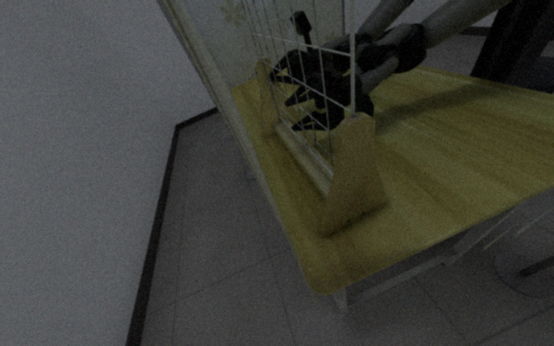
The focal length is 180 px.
Pixel x=228, y=183 vs the wire grid panel @ x=353, y=91, which is nearer the lens?
the wire grid panel @ x=353, y=91
the depth at pixel x=273, y=251?
108.0 centimeters
What is the depth value of pixel x=246, y=188?
150.2 centimeters
